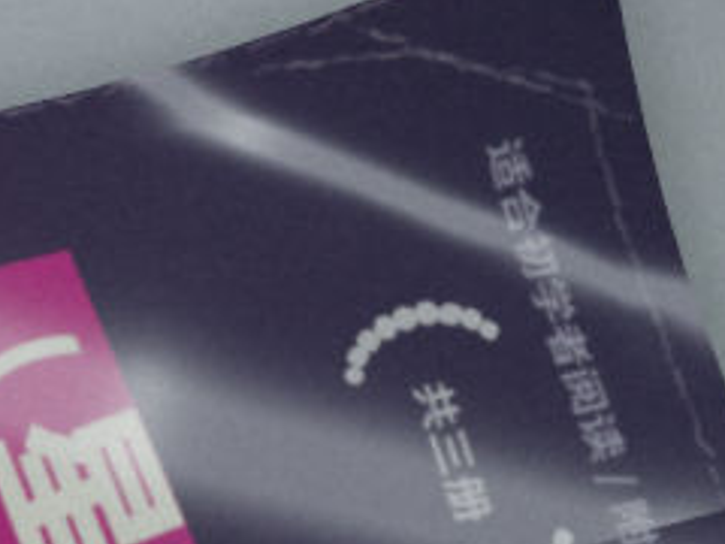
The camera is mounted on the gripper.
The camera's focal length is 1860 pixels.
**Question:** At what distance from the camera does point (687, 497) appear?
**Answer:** 17.5 centimetres

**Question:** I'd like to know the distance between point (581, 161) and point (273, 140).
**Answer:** 3.0 centimetres

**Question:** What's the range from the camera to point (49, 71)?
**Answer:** 19.8 centimetres

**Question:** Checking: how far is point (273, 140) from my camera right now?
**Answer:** 18.5 centimetres

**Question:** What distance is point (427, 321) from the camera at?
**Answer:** 17.9 centimetres

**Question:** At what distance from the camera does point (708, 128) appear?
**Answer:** 20.2 centimetres

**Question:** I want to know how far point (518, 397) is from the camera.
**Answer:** 17.7 centimetres

